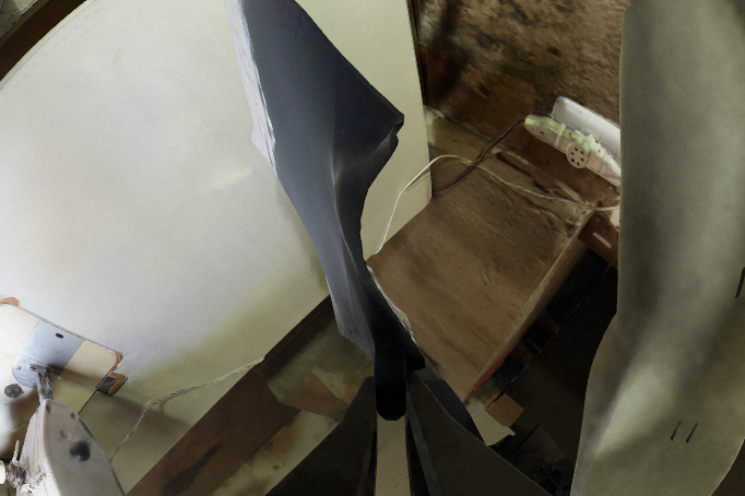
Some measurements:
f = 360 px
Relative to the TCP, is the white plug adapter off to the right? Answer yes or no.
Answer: Yes
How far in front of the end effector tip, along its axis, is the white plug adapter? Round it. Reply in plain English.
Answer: Roughly 32 cm ahead of the tips.
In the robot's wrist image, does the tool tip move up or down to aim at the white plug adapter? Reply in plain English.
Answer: Go up.
